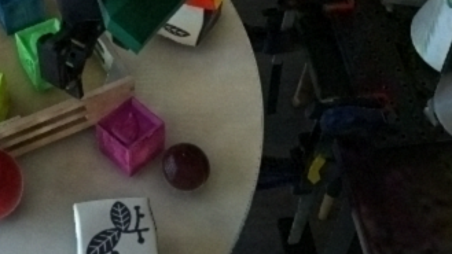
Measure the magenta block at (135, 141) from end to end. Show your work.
Real size ≈ 7.5 cm
Edges: (111, 111), (150, 160)
Apparent size = √((150 − 111)² + (160 − 111)²) = 63 px
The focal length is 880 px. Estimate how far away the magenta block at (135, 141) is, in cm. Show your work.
Distance = focal length × real size ÷ apparent size = 880 × 7.5 ÷ 63 = 104.8 cm
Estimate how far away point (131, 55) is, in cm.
110.3
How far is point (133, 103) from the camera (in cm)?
99.6
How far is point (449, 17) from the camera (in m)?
1.068
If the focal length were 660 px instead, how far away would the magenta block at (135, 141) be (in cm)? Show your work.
Distance = focal length × real size ÷ apparent size = 660 × 7.5 ÷ 63 = 78.6 cm
